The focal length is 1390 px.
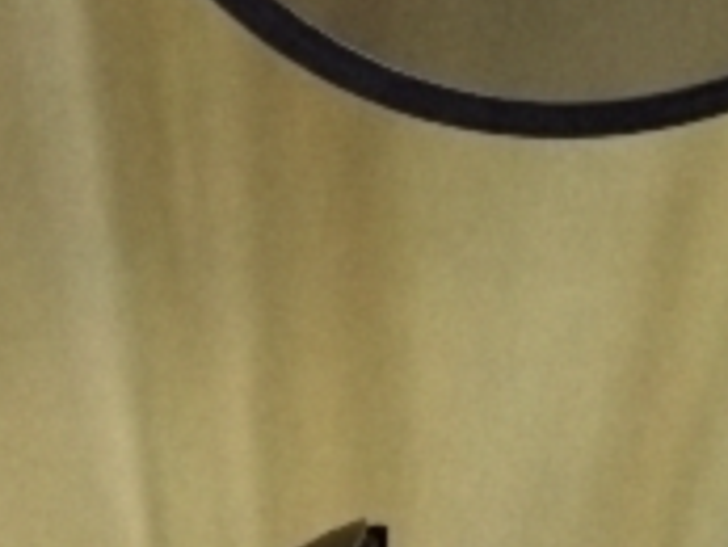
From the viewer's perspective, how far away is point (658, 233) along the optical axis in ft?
0.862

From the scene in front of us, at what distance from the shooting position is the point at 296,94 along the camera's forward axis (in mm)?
227

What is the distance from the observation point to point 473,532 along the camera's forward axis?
314 millimetres

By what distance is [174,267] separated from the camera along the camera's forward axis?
24.7 cm

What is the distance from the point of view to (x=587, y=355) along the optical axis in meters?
0.282

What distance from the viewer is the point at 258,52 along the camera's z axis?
0.722 feet

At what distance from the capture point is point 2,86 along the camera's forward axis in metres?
0.217

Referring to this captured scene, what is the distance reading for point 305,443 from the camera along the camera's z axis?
284 millimetres

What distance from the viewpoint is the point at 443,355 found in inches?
10.80
